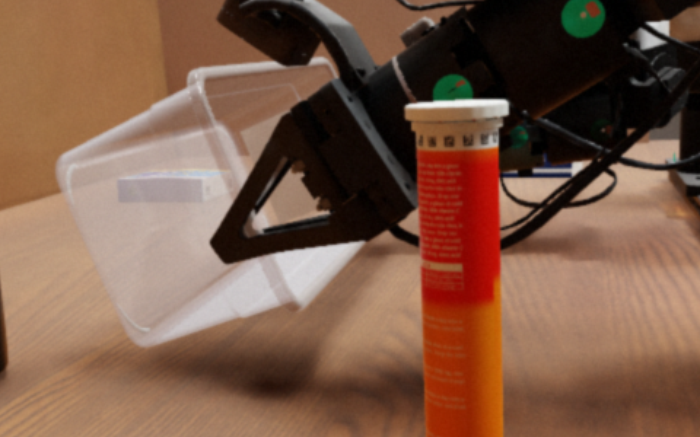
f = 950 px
How far is the orange container near (470, 281) from where the picture was taken?
(A) 150 mm (B) 319 mm (C) 71 mm

B

Not the pixel distance, the real one: how far is the surface at (89, 433) from the orange container near (470, 281)?
(A) 321 mm (B) 188 mm (C) 110 mm

B

Give me the range from the camera to the surface at (337, 434).
(A) 217 mm (B) 704 mm (C) 391 mm (D) 1266 mm

C

Depth estimate for the surface at (50, 351), please.
(A) 525 mm (B) 246 mm

A

At what distance from the camera does the surface at (686, 136) appear?
(A) 485 mm (B) 904 mm

B

The surface at (48, 131) and the surface at (18, 343): which is further from the camera?
(A) the surface at (48, 131) (B) the surface at (18, 343)

A

